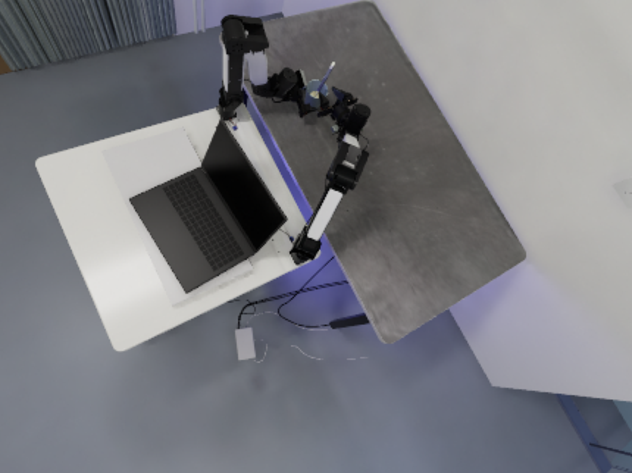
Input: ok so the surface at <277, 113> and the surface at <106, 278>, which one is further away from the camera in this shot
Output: the surface at <277, 113>
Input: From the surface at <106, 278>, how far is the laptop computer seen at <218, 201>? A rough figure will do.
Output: roughly 0.4 m
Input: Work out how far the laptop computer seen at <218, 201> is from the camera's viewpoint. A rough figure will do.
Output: roughly 1.3 m
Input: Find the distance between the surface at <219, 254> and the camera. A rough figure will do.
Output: roughly 1.2 m
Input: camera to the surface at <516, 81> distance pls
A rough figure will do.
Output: roughly 1.4 m
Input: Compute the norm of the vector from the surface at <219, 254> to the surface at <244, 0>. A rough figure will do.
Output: roughly 1.9 m
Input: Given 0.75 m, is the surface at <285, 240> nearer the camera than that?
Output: no
